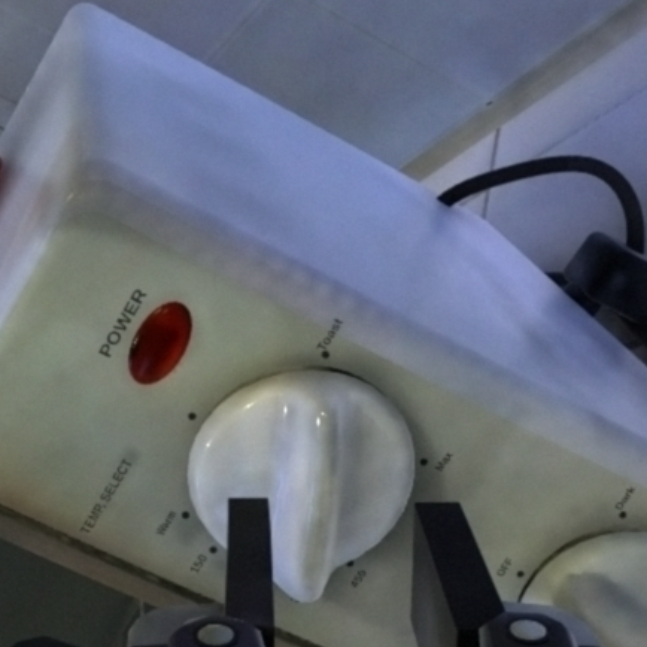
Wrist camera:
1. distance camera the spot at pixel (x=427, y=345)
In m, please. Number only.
0.214
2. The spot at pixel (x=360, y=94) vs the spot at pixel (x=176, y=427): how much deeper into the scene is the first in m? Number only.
0.329
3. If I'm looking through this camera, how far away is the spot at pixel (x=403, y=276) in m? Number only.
0.251
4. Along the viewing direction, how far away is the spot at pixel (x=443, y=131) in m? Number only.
0.551
